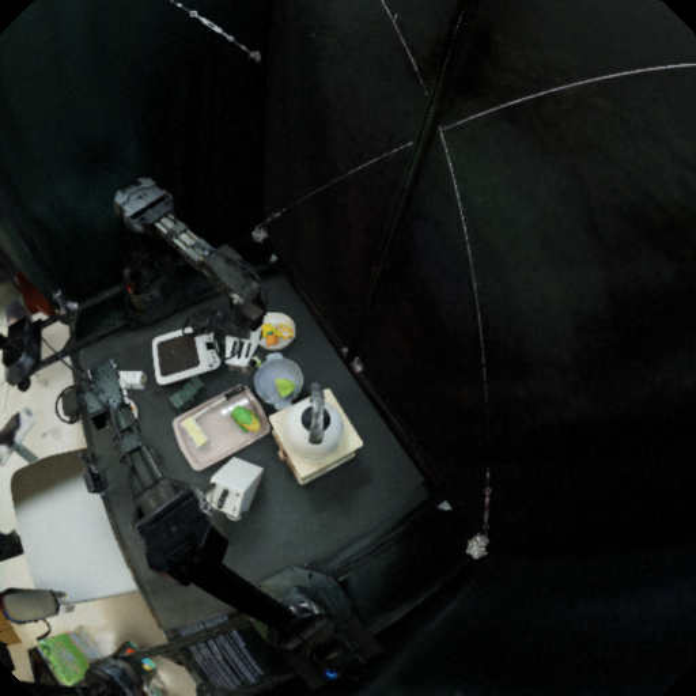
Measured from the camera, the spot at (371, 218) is 55.9 centimetres away.
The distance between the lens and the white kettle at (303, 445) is 58.6 centimetres.
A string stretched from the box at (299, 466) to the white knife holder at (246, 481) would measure 11.2 centimetres.
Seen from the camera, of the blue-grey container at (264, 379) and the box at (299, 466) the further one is the blue-grey container.
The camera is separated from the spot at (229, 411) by 75.1 centimetres.
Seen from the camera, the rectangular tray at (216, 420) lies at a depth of 73.2 centimetres.
